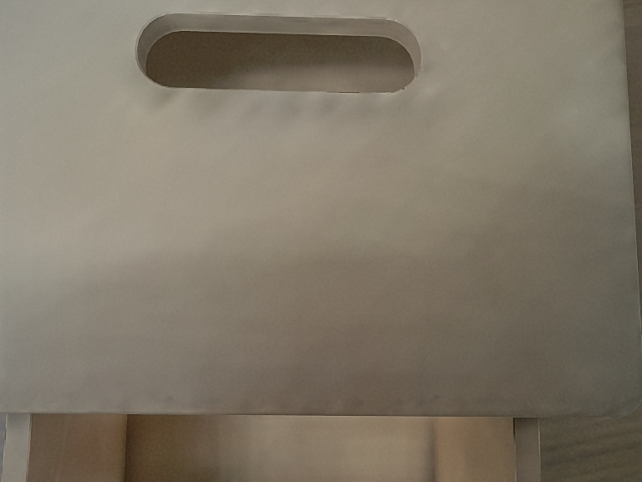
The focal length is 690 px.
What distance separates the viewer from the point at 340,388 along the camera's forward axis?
0.14 meters

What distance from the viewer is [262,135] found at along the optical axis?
14.4cm

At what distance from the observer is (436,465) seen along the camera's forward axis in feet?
0.74

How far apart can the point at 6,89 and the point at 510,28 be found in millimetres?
107

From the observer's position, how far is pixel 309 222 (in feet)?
0.46

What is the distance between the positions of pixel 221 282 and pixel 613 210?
8.3 cm

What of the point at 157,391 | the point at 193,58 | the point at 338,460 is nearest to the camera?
the point at 157,391

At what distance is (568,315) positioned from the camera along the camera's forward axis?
141mm

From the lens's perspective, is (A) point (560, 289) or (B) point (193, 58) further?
(B) point (193, 58)

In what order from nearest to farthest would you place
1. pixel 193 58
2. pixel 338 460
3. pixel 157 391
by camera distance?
pixel 157 391 → pixel 338 460 → pixel 193 58

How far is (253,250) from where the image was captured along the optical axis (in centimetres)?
14.0

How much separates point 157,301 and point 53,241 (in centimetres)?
2.4

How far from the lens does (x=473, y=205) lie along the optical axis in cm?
14.3

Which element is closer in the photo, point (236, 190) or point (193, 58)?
point (236, 190)

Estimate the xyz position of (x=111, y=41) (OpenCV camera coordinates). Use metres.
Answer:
(-0.044, -0.042, 0.145)

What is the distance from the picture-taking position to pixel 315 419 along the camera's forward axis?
0.23 m

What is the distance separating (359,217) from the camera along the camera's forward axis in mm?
142

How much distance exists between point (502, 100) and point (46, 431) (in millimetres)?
123

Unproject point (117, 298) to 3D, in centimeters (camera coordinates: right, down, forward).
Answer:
(-4.0, 1.1, 13.8)

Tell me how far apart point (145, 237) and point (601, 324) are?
0.09 meters

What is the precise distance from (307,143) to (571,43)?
61 millimetres

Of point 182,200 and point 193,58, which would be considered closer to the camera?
point 182,200

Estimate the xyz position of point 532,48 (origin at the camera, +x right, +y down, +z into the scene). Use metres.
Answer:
(0.046, -0.041, 0.149)
